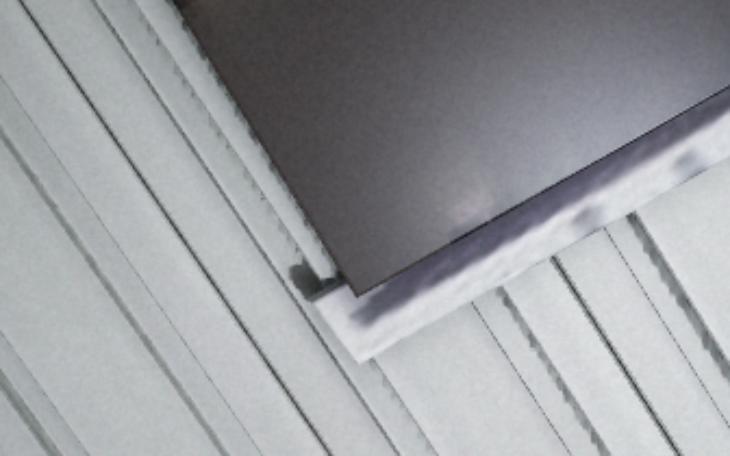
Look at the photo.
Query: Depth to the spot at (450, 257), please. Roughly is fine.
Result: It's roughly 0.38 m from the lens.
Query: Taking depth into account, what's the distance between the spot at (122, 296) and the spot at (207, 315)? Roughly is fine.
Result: It's about 0.03 m.
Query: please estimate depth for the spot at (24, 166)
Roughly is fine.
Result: Depth: 0.37 m.
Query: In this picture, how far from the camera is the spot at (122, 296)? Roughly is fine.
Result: Somewhere near 0.39 m.
